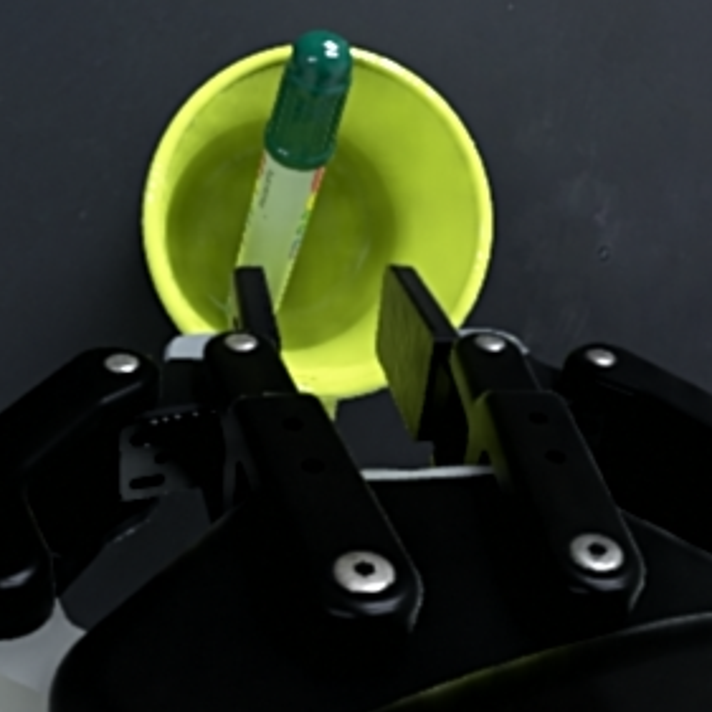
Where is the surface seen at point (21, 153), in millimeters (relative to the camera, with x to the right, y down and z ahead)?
(-116, -69, 264)

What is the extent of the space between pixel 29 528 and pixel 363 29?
0.815 feet

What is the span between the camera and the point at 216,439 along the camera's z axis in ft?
0.414

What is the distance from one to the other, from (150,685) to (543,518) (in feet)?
0.146

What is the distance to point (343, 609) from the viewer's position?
0.074m

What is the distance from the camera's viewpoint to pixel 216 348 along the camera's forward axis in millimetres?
125

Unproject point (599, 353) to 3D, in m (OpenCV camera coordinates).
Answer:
(0.041, 0.001, 0.135)

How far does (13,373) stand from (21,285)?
3.2 cm

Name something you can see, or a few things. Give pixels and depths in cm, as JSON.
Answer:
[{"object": "green marker", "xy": [282, 226], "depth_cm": 21.9}]

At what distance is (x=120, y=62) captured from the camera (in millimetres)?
268

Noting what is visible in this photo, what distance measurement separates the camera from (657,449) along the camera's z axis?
0.134m

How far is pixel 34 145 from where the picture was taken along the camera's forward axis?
0.264 metres

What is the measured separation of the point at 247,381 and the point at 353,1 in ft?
0.704

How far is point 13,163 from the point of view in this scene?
263 mm

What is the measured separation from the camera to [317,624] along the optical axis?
7.6 centimetres
